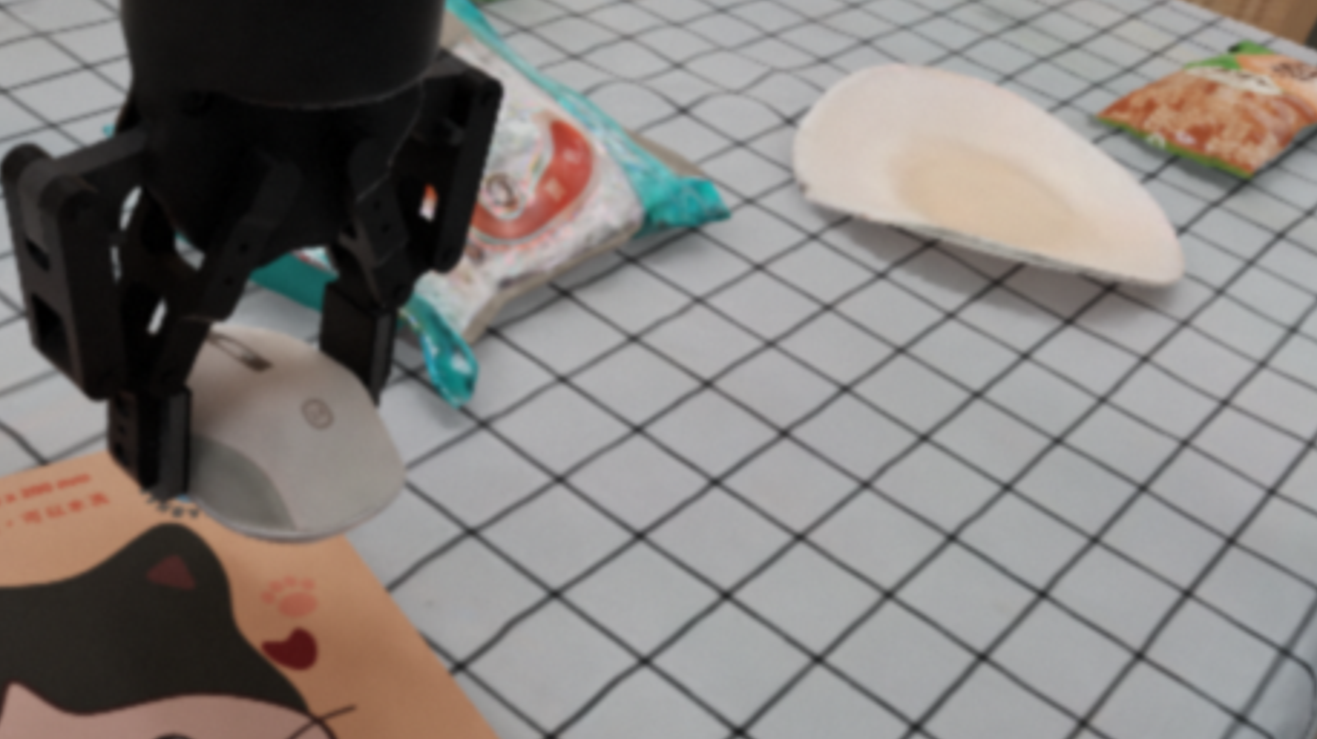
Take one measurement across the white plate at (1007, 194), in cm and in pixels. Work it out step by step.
Actual size ≈ 19.6 cm
Edge pixels: (803, 118), (1164, 215)
Apparent size = √((1164 − 803)² + (215 − 118)²) = 374 px
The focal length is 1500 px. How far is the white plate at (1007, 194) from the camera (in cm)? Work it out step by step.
Distance from the camera = focal length × actual size / apparent size = 1500 × 19.6 / 374 = 78.6 cm
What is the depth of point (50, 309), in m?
0.362
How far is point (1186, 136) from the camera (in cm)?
85.2
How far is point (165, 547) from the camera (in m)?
0.486
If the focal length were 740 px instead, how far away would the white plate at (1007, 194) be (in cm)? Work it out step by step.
Distance from the camera = focal length × actual size / apparent size = 740 × 19.6 / 374 = 38.8 cm
